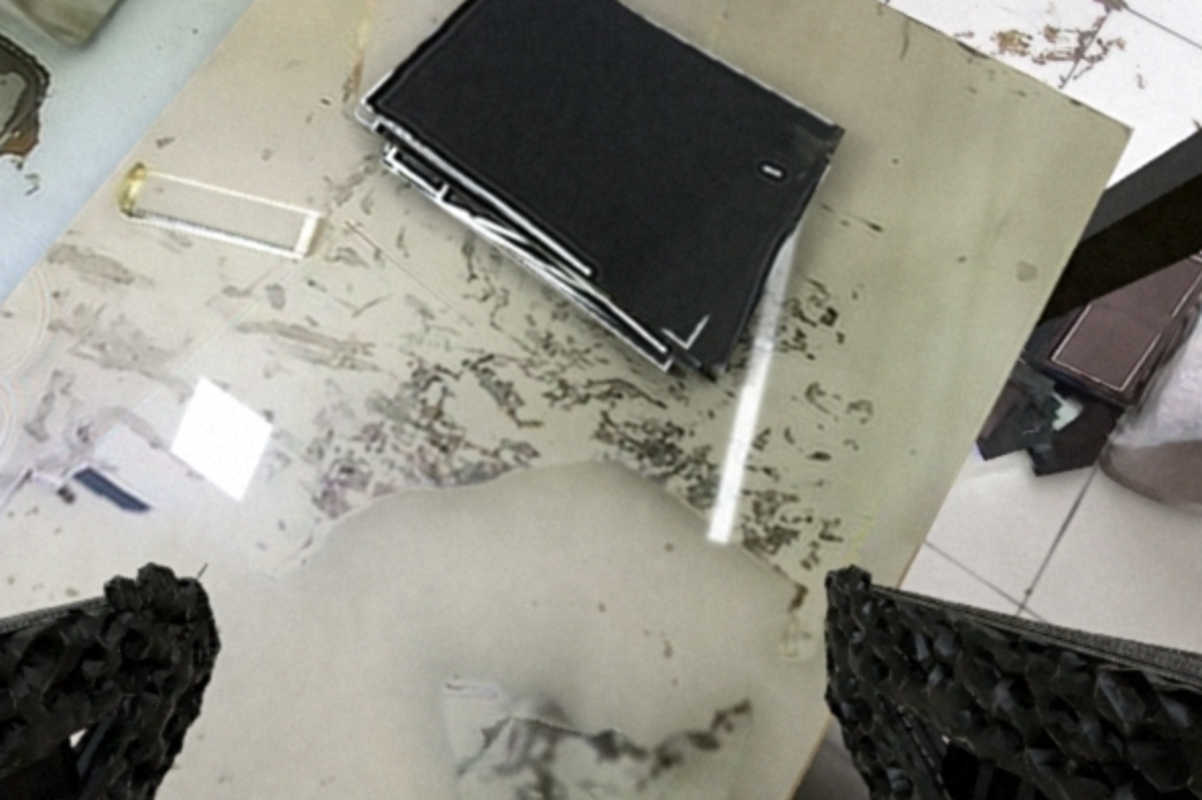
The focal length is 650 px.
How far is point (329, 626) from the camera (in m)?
0.181
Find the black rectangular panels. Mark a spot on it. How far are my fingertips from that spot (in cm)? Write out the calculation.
Where the fingertips would meet: pixel (513, 623), depth ≈ 9.7 cm
Black rectangular panels: pixel (671, 124), depth ≈ 19.6 cm
Ahead = object depth − fingertip depth = 19.6 − 9.7 = 9.9 cm
Right of the fingertips ≈ 4.5 cm
Down from the fingertips ≈ -11.9 cm
Straight-line distance = √(ahead² + right² + down²) = √(9.9² + 4.5² + (-11.9)²) = 16.1 cm
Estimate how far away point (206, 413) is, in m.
0.192
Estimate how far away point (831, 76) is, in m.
0.213
